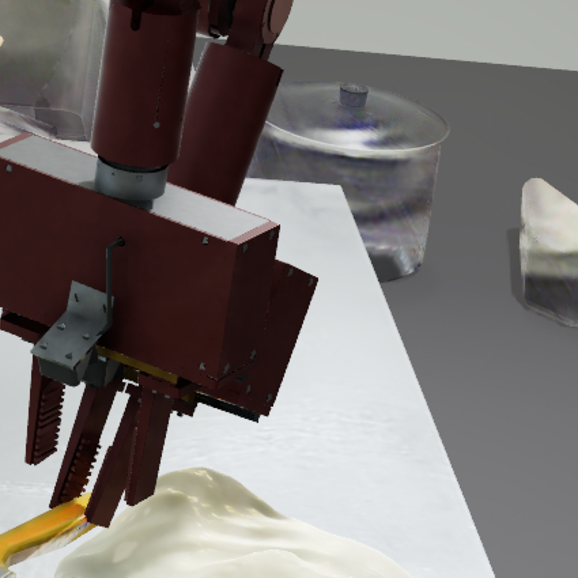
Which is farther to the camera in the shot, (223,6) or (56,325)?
(223,6)

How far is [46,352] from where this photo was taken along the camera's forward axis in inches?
80.31

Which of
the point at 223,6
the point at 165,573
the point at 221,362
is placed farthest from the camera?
the point at 165,573

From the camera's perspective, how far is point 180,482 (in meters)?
2.433

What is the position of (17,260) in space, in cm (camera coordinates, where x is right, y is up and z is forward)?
(-14.4, 1.5, 207.3)

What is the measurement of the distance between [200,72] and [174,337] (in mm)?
212

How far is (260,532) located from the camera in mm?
2415

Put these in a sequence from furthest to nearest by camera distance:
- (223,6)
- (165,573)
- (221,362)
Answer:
(165,573) > (223,6) > (221,362)

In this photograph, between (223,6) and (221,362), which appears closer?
(221,362)

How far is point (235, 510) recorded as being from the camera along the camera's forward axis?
2.439 metres

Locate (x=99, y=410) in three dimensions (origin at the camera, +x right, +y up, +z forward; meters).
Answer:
(-0.106, -0.068, 2.195)

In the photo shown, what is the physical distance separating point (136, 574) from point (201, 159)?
0.324 m

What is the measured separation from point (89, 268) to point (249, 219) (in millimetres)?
90

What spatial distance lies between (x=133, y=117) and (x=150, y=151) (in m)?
0.021

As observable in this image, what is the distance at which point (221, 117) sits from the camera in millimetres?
2175

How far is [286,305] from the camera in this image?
2.152 metres

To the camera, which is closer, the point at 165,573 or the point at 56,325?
the point at 56,325

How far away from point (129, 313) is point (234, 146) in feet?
0.560

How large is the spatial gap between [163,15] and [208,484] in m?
0.520

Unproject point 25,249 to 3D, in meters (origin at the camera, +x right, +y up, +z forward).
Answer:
(-0.139, 0.021, 2.068)

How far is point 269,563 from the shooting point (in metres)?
2.326

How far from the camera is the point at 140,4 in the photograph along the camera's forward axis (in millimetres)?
2000

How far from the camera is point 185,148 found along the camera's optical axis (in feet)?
7.146
